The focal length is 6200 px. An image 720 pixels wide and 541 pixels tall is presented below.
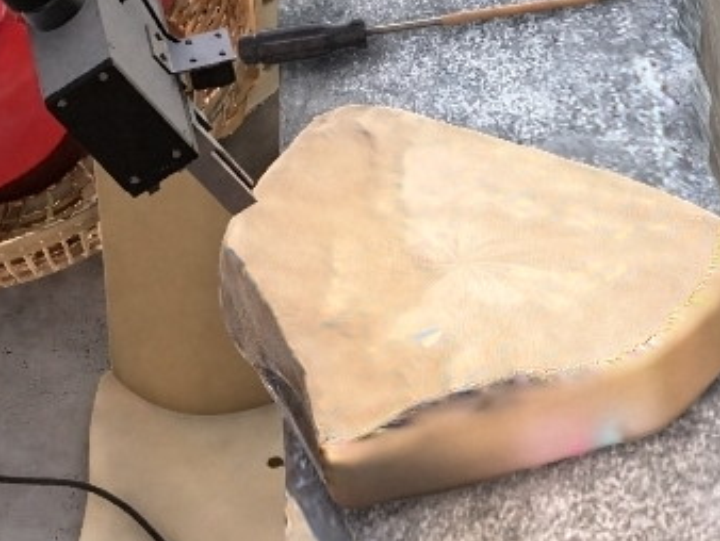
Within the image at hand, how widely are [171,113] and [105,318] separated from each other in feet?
2.738

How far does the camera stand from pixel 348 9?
12.116 ft

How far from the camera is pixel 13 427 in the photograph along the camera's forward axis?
13.250 ft

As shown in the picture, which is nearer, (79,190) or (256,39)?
(256,39)

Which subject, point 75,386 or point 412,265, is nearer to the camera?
point 412,265

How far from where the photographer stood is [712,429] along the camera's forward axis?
11.103 feet

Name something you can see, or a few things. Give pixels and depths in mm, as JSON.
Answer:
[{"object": "black handled screwdriver", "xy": [273, 41], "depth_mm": 3652}, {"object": "tan stone", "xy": [512, 299], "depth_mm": 3402}]

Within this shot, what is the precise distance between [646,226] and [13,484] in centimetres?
70.6

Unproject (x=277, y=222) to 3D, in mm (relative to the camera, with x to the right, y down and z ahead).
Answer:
(-46, -27, 3484)

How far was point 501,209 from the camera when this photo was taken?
3.455 m

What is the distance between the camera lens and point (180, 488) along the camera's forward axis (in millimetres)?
3938

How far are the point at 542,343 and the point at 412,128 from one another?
199 mm

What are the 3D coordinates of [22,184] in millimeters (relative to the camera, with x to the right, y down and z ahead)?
(-224, -57, 4119)

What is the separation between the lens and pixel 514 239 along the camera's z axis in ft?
11.274

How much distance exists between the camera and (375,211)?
3.474m

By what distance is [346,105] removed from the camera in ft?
11.634

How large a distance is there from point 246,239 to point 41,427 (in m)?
0.589
